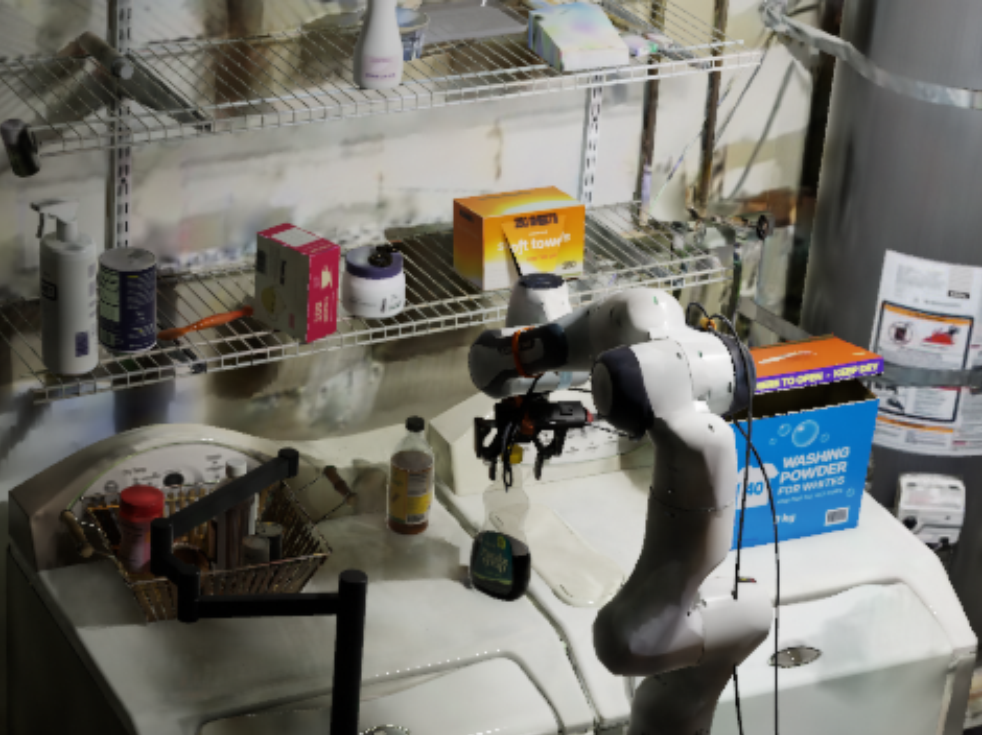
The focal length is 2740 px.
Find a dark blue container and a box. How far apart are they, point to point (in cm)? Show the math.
Dark blue container: at (122, 274), depth ≈ 404.5 cm
Box: at (299, 253), depth ≈ 412.7 cm
Gap across the image ≈ 25.6 cm
Depth gap = 412.7 - 404.5 = 8.2 cm
Straight-line distance = √(gap across the image² + depth gap²) = √(25.6² + 8.2²) = 26.9 cm
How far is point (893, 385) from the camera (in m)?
4.764
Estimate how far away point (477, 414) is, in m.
4.463
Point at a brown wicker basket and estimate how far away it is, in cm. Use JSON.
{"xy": [299, 577], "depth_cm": 411.9}
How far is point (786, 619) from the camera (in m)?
4.231
